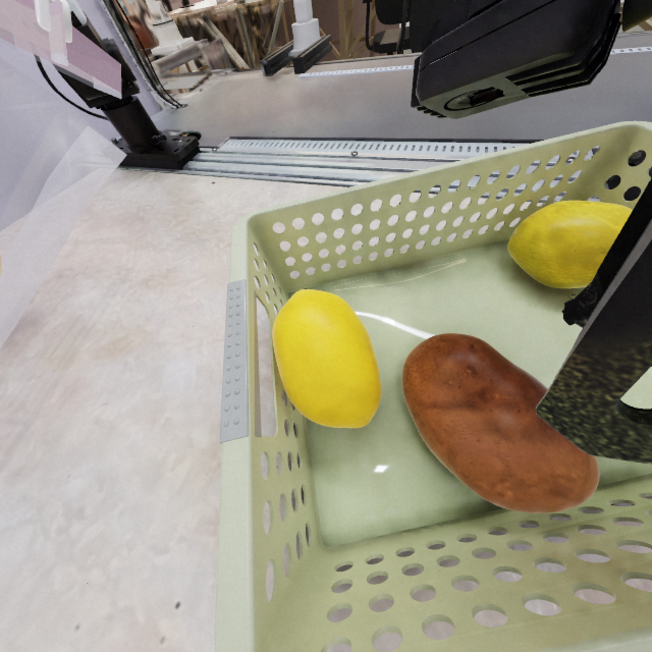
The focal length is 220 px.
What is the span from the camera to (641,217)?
0.276 feet

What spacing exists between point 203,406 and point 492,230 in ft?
0.975

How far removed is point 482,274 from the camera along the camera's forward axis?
194mm

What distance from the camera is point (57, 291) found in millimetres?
271

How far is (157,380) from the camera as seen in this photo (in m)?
0.192

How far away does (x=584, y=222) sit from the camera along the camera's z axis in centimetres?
14.4

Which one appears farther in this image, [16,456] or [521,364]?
[16,456]

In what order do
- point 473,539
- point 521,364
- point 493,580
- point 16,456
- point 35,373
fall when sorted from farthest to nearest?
1. point 35,373
2. point 16,456
3. point 521,364
4. point 473,539
5. point 493,580

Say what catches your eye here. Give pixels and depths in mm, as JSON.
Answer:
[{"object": "yellow lemon", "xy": [317, 379], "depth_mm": 108}, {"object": "reddish brown potato", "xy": [509, 469], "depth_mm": 90}]

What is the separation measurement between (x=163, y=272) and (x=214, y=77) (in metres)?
0.886

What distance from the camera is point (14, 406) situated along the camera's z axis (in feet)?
0.646

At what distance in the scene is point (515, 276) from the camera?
0.617ft

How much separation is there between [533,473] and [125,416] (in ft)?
0.862

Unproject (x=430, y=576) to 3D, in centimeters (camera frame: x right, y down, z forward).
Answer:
(4.0, 9.5, 8.4)

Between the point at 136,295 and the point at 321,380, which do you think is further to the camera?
the point at 136,295

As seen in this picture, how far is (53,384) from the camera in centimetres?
20.4

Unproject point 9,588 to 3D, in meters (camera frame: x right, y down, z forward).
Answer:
(-0.192, 0.159, 0.134)

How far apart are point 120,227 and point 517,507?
50.6 centimetres
